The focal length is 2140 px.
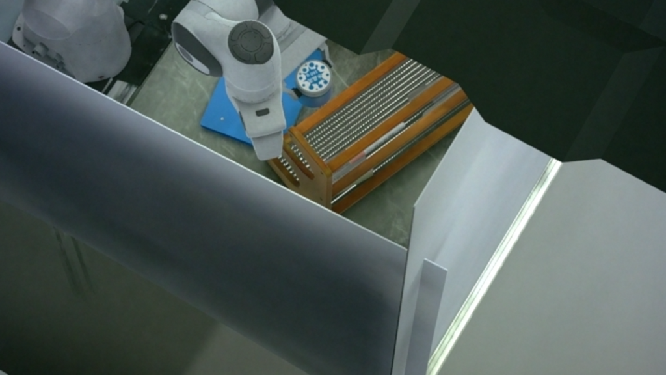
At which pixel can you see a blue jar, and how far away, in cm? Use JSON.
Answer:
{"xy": [323, 99], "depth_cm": 374.9}

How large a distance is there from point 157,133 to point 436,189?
53.7 centimetres

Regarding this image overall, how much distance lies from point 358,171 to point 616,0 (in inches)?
73.80

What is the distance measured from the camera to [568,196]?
4702 mm

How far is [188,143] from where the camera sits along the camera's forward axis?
119.67 inches

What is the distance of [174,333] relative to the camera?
15.057 ft

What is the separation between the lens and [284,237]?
3213 mm

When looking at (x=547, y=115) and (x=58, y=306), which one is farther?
(x=58, y=306)

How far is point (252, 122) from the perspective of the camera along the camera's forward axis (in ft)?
10.897

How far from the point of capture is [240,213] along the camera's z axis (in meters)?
3.222

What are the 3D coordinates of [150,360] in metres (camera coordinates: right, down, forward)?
(-0.389, 0.368, 4.569)

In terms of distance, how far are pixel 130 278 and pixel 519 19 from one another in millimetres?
2861

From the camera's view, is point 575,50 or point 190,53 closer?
point 575,50

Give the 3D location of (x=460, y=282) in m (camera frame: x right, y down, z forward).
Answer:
(0.215, 0.160, 3.607)

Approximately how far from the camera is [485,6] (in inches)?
72.09

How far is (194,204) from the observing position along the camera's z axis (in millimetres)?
3308

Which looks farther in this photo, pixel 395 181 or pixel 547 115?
pixel 395 181

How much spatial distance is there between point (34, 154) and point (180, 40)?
1.465 ft
